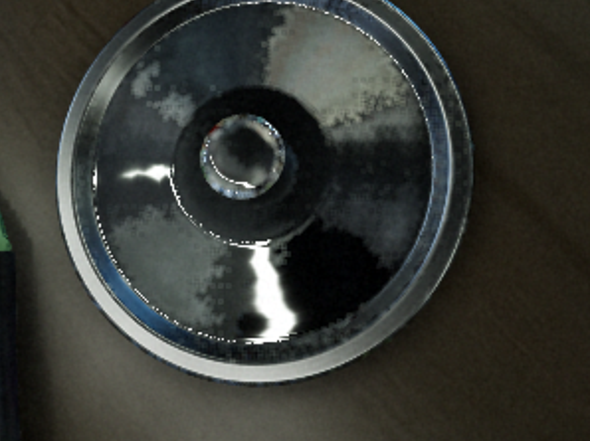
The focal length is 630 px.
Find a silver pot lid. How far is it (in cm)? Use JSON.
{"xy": [252, 127], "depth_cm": 13.0}
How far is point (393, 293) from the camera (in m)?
0.13
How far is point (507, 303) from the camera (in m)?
0.12
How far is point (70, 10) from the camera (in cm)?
16.6
